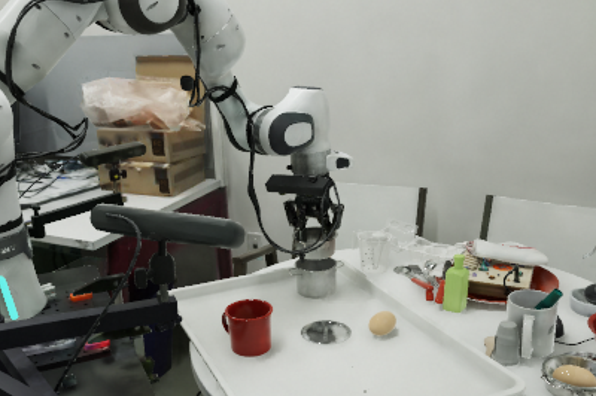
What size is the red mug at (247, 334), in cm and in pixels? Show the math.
Real size ≈ 11.5 cm
Endpoints: (247, 299), (247, 356)
Apparent size = 356 − 299 = 57 px
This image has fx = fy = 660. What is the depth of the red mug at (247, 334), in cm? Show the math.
Distance = focal length × real size ÷ apparent size = 660 × 11.5 ÷ 57 = 133.2 cm
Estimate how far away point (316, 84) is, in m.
2.285
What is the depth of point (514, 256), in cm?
142.9
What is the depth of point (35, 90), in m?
2.898
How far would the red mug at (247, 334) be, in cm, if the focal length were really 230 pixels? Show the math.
Distance = focal length × real size ÷ apparent size = 230 × 11.5 ÷ 57 = 46.4 cm
